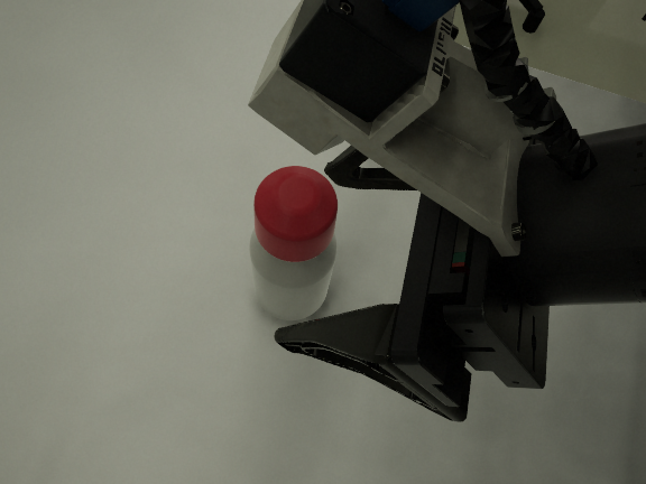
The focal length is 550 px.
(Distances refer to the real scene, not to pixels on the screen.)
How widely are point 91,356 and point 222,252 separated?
12.7cm

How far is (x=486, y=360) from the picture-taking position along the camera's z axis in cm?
18.1

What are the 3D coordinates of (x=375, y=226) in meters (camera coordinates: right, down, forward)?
(0.046, -0.013, 0.488)

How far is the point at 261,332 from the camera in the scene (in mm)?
444

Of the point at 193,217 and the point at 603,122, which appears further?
the point at 603,122

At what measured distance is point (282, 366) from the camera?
43.5cm

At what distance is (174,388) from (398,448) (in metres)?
0.175

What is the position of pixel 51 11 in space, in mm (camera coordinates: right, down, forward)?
(-265, -225, 553)

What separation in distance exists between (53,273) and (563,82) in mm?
517

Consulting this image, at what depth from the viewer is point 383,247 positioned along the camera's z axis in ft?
1.578

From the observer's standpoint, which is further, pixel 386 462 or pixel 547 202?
pixel 386 462

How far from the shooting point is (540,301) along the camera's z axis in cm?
18.4

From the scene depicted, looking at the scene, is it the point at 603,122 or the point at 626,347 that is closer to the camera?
the point at 626,347

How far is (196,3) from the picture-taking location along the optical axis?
571mm

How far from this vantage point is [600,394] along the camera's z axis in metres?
0.444

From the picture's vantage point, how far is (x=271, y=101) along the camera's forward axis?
0.496 feet

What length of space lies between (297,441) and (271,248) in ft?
0.556
